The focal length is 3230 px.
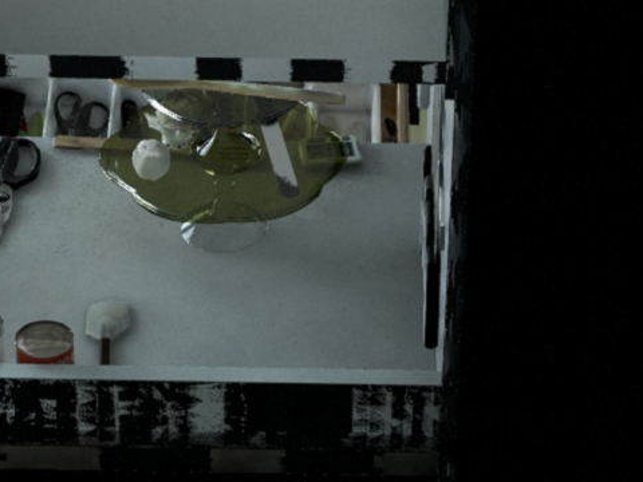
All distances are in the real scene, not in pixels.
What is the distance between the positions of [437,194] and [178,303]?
427mm

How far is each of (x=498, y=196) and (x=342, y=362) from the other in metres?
0.418

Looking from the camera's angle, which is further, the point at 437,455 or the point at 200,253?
the point at 200,253

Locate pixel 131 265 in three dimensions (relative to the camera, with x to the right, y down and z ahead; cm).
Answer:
(-24.2, 3.2, 411.6)

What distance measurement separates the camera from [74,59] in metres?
3.505

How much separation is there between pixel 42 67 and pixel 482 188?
1.686 ft

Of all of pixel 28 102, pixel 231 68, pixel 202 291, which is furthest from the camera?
pixel 28 102

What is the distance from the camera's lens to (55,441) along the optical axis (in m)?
3.822

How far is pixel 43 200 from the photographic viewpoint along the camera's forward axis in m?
4.230

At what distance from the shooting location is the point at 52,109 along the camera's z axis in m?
4.626

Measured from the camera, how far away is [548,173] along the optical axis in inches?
142.46

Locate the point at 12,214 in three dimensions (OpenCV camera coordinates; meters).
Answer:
(-0.402, -0.034, 4.203)

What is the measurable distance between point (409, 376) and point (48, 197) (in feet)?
2.245

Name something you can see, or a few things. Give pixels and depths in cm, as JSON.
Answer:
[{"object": "small garlic bulb", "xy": [149, 166], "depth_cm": 404.4}]

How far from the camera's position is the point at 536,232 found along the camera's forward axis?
366.7 cm

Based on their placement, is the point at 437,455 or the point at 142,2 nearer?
the point at 142,2

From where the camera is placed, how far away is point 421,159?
431.7 cm

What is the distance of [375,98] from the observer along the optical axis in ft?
15.239
